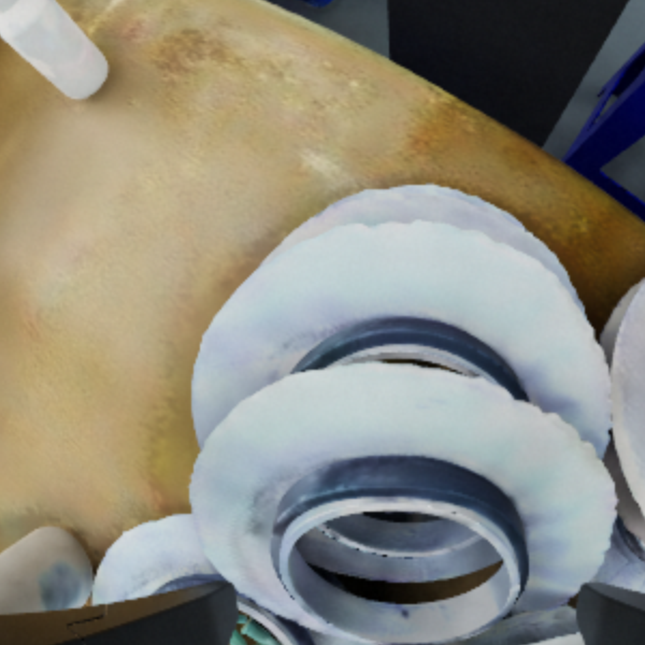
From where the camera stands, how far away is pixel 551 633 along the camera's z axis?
12.4 cm

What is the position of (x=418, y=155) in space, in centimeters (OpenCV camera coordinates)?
(3.2, -5.8, 16.7)

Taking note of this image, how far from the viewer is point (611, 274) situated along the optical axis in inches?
5.99

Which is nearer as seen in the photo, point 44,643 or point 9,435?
point 44,643

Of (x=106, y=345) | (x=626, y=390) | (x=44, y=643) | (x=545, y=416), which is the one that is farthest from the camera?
(x=106, y=345)

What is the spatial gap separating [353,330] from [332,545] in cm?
7.1

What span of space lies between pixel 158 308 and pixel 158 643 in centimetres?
12.2

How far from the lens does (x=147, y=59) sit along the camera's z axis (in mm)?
191

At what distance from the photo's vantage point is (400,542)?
0.129m

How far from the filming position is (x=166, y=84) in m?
0.187

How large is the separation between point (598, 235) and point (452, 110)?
0.069m

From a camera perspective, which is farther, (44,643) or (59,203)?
(59,203)

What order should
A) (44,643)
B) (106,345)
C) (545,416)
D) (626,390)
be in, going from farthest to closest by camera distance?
(106,345) → (626,390) → (545,416) → (44,643)

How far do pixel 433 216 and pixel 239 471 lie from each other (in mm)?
84

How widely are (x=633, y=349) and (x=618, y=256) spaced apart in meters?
0.043

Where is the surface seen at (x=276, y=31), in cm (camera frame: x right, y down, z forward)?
(-2.3, -11.7, 18.3)

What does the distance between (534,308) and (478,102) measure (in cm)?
30.5

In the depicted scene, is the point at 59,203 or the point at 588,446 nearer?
the point at 588,446

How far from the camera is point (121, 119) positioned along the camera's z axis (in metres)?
0.189

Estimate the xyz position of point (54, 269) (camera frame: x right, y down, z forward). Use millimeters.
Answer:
(-109, -21, 186)

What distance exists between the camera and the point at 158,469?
0.170 meters

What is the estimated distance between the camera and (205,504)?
12.4 cm

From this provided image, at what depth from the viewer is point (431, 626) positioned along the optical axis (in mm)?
126
